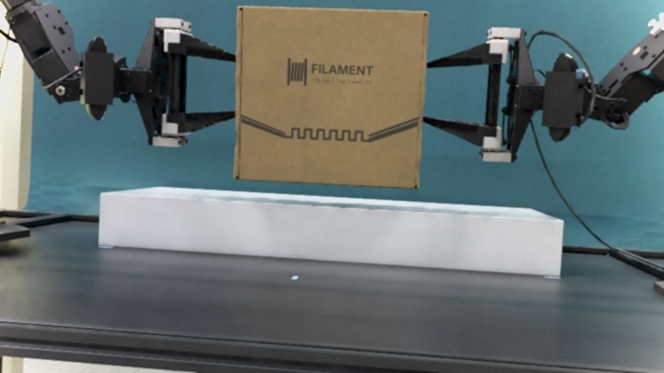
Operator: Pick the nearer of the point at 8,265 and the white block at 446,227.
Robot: The point at 8,265.
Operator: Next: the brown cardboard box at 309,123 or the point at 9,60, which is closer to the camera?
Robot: The brown cardboard box at 309,123.
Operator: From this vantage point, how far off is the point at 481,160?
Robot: 1.100 metres.
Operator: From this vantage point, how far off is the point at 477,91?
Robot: 1.097 metres.
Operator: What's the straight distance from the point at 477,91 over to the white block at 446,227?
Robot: 0.342 metres.
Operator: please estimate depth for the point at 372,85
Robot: 0.792 metres.
